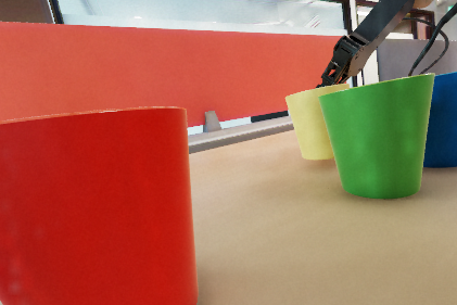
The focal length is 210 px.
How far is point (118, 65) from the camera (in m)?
0.572
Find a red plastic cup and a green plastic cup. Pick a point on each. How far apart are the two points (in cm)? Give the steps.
Red plastic cup: pixel (113, 242), depth: about 5.6 cm
Green plastic cup: pixel (384, 149), depth: about 13.9 cm
Offset in the image plane: about 13.1 cm
Depth offset = 13.9 - 5.6 = 8.3 cm
Straight-line distance = sqrt(offset in the image plane^2 + depth offset^2) = sqrt(13.1^2 + 8.3^2) = 15.5 cm
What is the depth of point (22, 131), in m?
0.044
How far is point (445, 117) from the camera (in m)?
0.175
